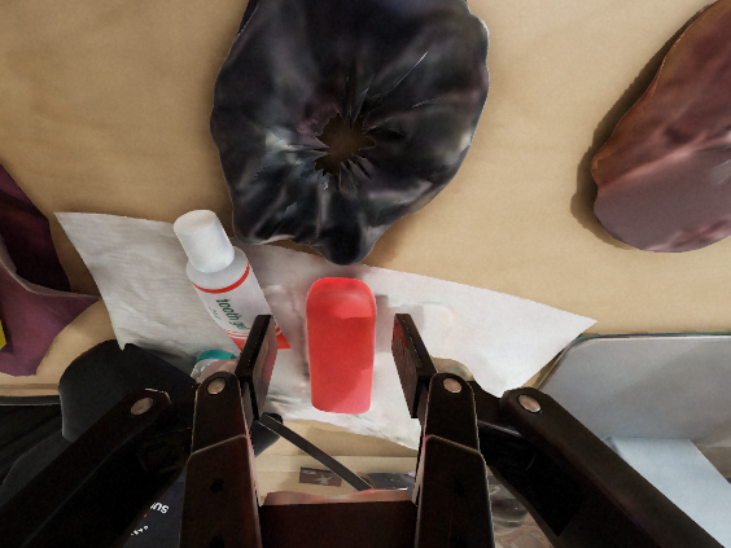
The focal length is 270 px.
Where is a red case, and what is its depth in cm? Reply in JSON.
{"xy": [333, 334], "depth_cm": 14.0}
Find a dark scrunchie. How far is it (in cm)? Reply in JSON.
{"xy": [392, 26], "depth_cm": 7.4}
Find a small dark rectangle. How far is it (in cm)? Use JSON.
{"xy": [306, 476], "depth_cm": 28.8}
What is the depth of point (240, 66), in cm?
7.9
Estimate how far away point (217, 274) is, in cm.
11.2
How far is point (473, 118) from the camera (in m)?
0.081
